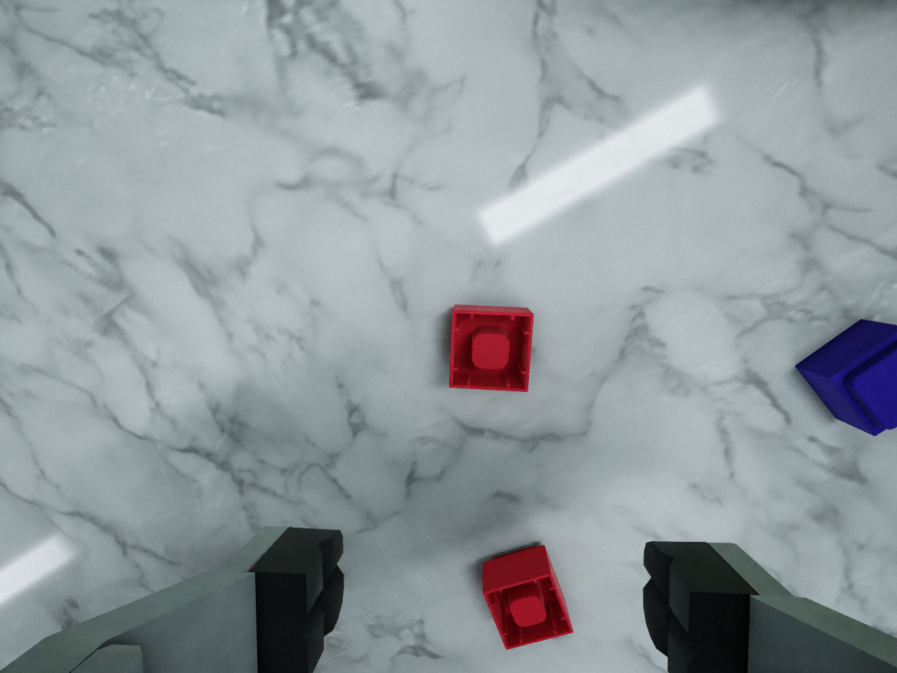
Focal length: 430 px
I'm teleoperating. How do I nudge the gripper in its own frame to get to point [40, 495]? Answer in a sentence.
The TCP reaches point [40, 495] after a tool-frame translation of 23.0 centimetres left, 4.5 centimetres down and 11.9 centimetres forward.
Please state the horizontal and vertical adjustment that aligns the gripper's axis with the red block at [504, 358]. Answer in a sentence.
Pointing the fingers straight at the red block at [504, 358] calls for a shift of 0.7 centimetres right and 3.2 centimetres up.
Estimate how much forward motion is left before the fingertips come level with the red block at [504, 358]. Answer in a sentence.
The remaining forward travel before the fingers are even with the red block at [504, 358] is 8.8 centimetres.
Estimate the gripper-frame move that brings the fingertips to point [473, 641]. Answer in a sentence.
Measured from the fingertips in the end effector's frame, point [473, 641] lies 0.6 centimetres left, 12.1 centimetres down and 13.3 centimetres forward.
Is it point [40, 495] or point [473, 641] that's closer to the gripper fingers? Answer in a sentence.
For point [40, 495] versus point [473, 641], the item nearer the tool tip is point [473, 641].
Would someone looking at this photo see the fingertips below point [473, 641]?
No.
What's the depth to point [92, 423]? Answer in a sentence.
From where the picture was taken, point [92, 423] is about 21.2 centimetres away.
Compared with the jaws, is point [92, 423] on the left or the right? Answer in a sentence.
To center on point [92, 423], the arm must translate left.
